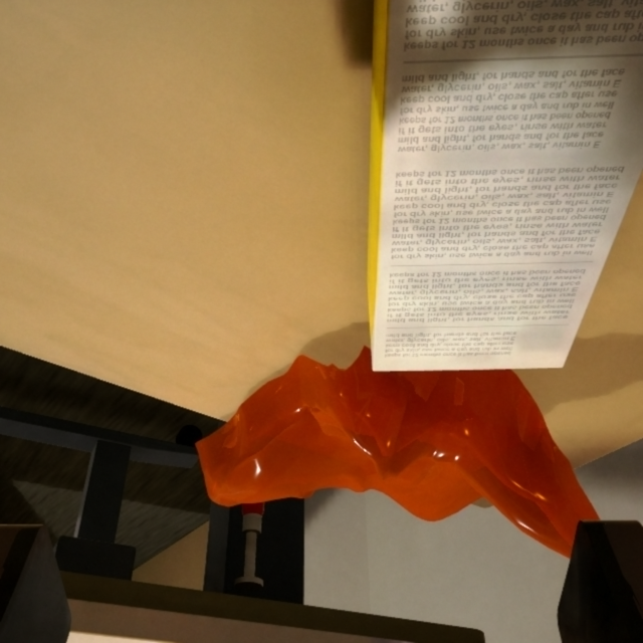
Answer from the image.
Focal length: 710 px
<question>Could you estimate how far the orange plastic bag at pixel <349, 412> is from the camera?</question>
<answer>8.6 inches</answer>
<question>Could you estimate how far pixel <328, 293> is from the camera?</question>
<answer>8.6 inches</answer>
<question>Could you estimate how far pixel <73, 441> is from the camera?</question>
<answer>65.9 inches</answer>
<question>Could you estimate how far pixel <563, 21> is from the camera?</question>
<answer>4.5 inches</answer>
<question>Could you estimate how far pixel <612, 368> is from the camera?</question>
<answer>9.9 inches</answer>
